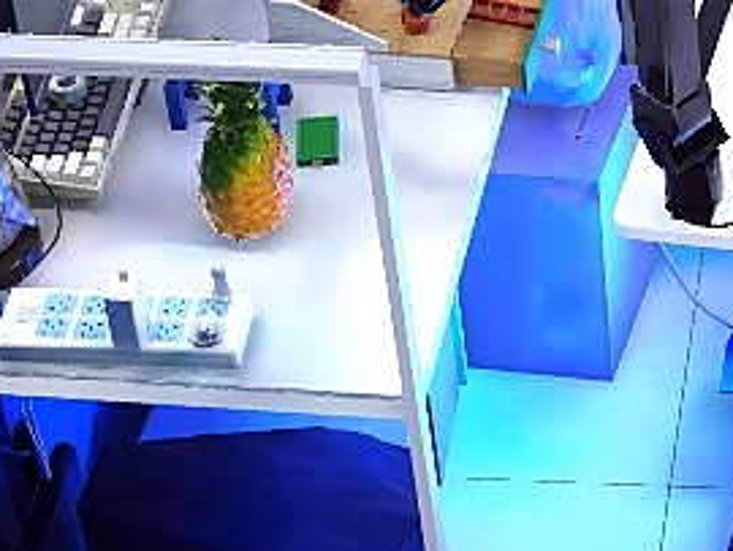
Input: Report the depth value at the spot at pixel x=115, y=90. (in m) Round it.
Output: 3.9
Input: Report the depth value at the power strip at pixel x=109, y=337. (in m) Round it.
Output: 3.6
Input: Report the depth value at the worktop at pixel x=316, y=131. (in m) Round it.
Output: 3.8
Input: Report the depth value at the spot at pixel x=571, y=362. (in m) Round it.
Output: 4.6
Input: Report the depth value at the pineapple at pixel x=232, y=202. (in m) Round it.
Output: 3.7
